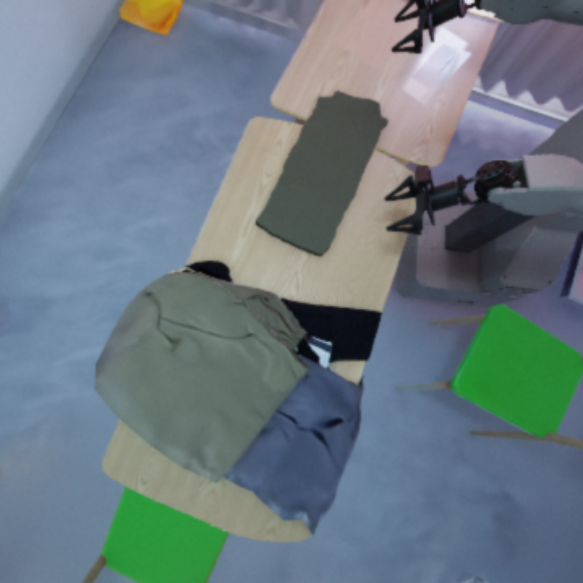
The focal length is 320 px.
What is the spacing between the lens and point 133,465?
0.76 m

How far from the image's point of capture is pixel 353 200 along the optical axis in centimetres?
110.8

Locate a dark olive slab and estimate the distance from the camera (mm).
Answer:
[324,154], 1122 mm

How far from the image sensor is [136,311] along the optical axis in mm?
793

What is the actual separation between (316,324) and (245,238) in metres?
0.34

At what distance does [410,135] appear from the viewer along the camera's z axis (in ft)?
3.95

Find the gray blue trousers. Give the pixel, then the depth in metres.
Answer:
(327,418), 0.853 metres

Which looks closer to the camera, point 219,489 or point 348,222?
point 219,489

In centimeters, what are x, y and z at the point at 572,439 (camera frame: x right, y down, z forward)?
(90.2, 51.1, 124.5)

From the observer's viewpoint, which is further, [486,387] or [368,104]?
[486,387]

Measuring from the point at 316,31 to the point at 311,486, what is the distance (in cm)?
145.8

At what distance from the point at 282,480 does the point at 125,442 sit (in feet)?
1.42

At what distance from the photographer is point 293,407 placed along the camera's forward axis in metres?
0.83

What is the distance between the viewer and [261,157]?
1.09 meters

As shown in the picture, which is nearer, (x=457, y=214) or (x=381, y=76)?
(x=381, y=76)

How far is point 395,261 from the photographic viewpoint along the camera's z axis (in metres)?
1.07

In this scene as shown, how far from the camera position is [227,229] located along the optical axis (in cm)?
100.5

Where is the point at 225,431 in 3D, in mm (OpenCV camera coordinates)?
(-171, 349, 747)

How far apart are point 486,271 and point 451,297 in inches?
7.03

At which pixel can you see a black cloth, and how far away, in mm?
(324, 319), 971 mm

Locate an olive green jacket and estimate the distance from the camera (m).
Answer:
[235, 339], 0.810 m
